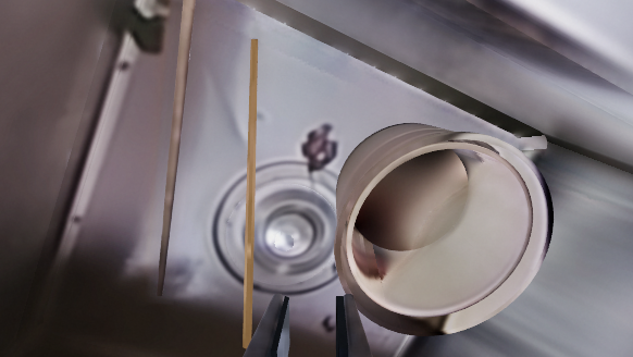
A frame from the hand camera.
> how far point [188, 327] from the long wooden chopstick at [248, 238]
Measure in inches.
3.7 inches
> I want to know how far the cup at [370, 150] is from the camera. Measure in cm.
26.4 centimetres
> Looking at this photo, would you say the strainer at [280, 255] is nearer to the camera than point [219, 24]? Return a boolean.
false
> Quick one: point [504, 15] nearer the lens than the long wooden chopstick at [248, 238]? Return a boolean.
true
